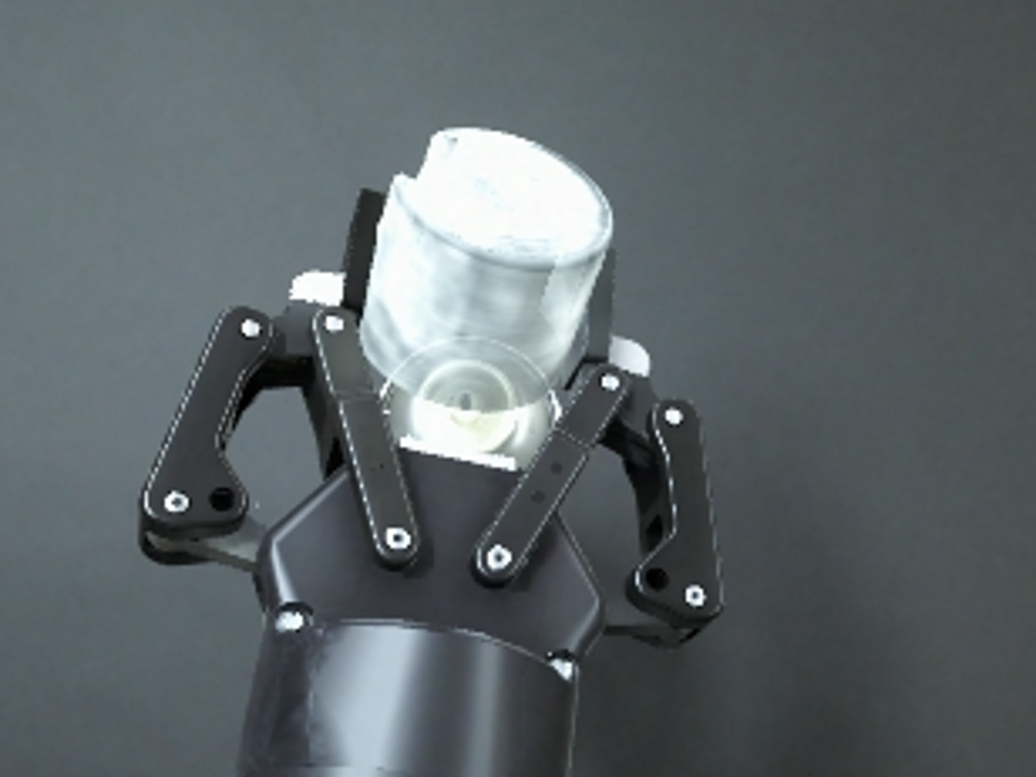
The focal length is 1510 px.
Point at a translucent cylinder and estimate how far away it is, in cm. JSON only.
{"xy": [539, 243], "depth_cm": 37.1}
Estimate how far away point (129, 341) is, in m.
0.652
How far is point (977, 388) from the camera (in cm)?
66.9
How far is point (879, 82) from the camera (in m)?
0.725
